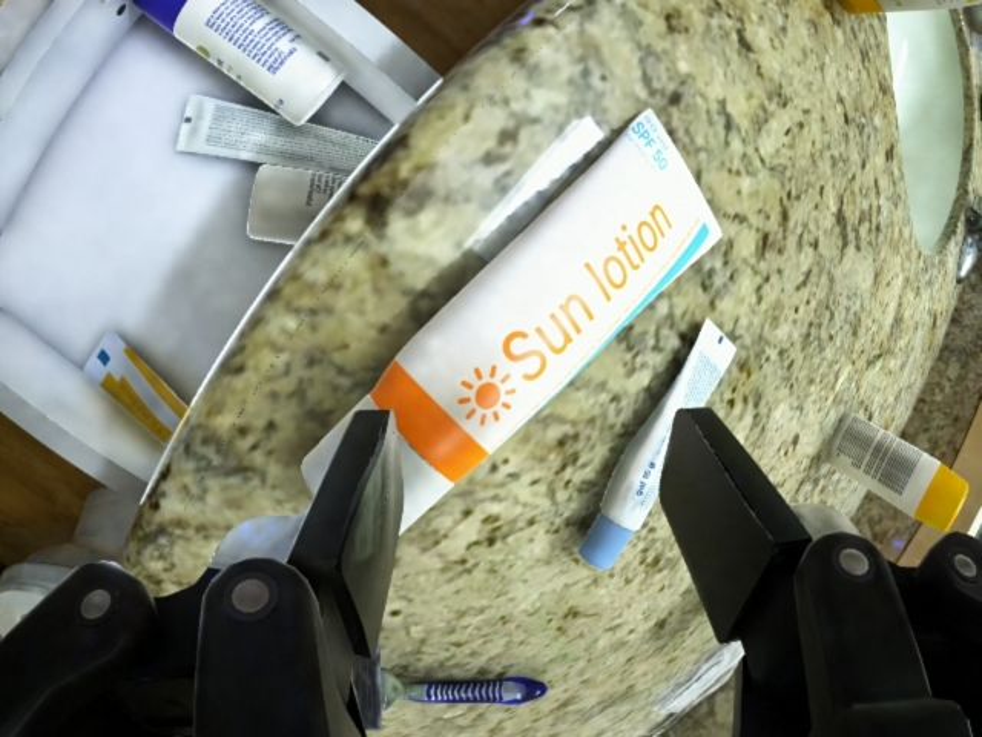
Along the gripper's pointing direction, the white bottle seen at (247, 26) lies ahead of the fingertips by 11.8 centimetres.
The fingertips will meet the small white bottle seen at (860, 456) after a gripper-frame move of 25.5 centimetres right, 11.4 centimetres down and 13.5 centimetres forward.
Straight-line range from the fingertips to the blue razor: 19.6 centimetres.
